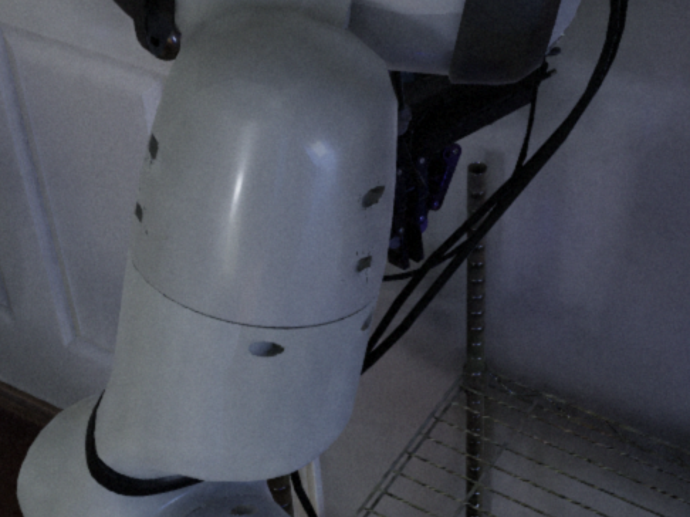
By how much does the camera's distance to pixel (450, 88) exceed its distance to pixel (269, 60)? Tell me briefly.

Around 54.5cm, I think.

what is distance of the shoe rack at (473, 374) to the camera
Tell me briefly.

165.5cm.

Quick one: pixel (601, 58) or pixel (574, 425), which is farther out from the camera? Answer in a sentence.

Pixel (574, 425) is the farther one.

